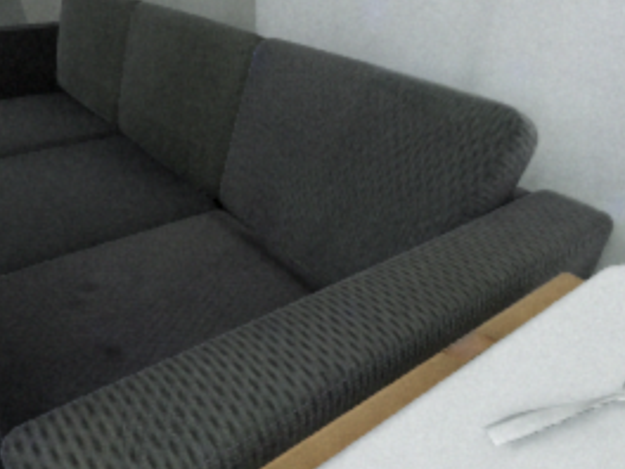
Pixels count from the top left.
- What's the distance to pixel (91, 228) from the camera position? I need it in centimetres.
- around 93.6 centimetres
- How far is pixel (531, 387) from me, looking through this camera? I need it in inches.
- around 11.9 inches
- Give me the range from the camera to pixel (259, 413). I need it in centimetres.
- around 33.4 centimetres
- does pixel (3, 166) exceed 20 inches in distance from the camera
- yes
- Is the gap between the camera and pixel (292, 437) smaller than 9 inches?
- no
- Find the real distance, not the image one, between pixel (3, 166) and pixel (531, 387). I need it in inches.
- around 51.2 inches
